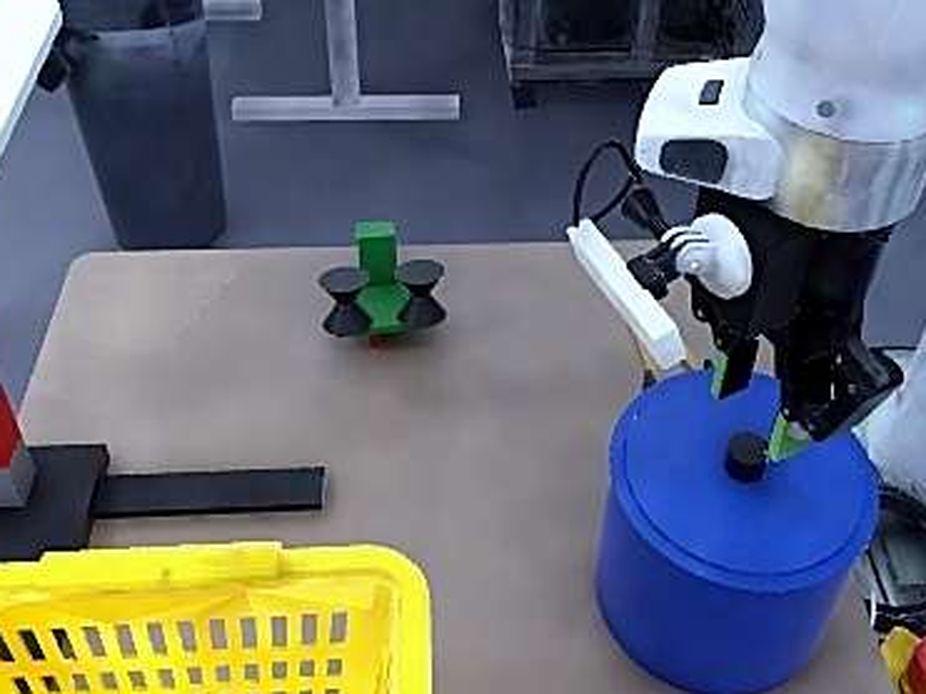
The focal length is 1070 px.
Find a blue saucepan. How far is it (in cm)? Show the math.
Location: (662, 622)
Edge pixels: (594, 565), (818, 646)
Size in the image = sqrt((818 - 594)^2 + (646 - 565)^2) = 238 px
Real size: about 14.6 cm
Depth = focal length * real size / size in the image = 1070 * 14.6 / 238 = 65.6 cm
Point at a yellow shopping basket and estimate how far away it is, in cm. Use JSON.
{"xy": [363, 580], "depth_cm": 51.8}
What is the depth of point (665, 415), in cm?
67.1
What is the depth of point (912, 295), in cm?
225.3
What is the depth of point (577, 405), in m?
0.846
